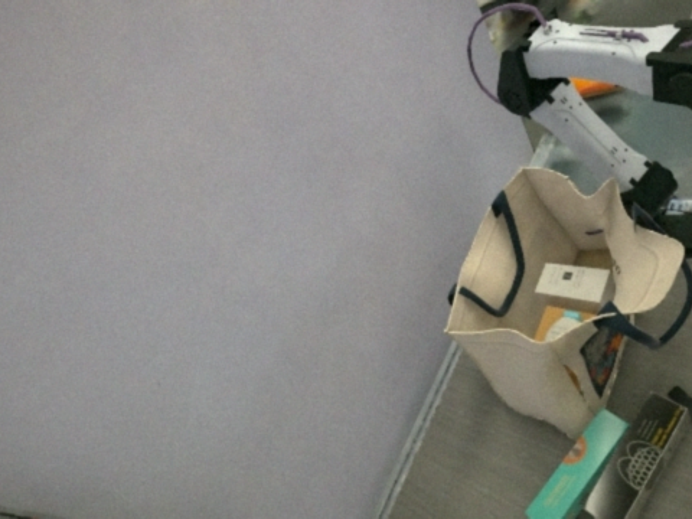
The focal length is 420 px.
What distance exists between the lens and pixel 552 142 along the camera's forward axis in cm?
99.8

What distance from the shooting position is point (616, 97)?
0.950m

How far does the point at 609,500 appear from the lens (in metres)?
0.507

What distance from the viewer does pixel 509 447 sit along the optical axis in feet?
2.182

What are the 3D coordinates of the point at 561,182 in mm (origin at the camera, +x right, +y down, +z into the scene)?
(333, -116, 599)

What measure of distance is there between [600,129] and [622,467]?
1.594 feet

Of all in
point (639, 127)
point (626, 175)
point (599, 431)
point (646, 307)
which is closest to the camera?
point (646, 307)

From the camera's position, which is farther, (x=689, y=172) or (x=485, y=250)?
(x=689, y=172)

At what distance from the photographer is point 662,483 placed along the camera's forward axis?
516 mm

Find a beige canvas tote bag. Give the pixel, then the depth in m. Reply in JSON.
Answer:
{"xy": [506, 260], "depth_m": 0.682}

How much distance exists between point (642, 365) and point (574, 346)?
0.173 m

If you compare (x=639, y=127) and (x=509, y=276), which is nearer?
(x=509, y=276)

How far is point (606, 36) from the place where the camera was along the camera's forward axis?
47.6 centimetres

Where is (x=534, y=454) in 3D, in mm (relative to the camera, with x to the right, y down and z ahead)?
(308, 310, 636)

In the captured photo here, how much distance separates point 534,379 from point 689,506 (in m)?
0.239

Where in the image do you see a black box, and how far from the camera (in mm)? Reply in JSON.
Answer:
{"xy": [655, 421], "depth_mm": 521}

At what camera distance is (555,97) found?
1.997ft

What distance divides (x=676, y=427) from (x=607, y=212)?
0.970 ft

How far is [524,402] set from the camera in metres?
0.641
